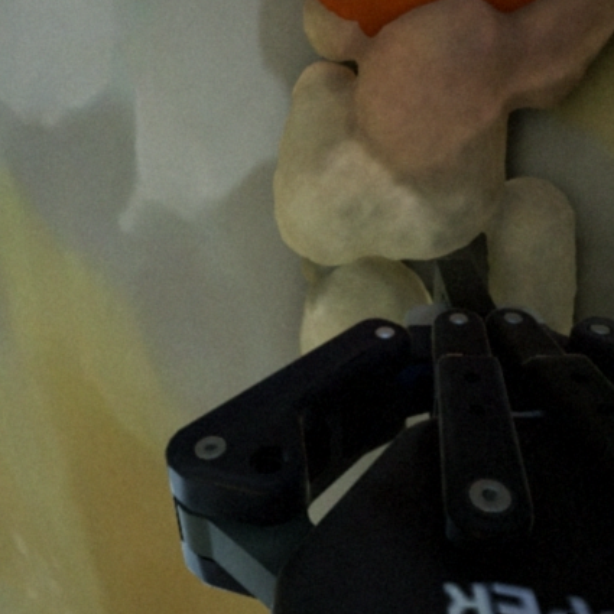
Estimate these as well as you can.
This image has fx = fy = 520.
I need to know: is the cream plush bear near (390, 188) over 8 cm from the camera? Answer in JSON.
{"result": true}
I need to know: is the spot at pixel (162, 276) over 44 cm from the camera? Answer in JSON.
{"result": false}
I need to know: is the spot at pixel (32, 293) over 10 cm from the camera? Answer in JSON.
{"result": true}
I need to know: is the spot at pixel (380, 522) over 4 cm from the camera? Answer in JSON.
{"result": true}
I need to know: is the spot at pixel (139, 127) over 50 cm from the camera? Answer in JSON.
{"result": false}
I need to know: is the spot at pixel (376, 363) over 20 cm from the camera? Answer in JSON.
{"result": false}
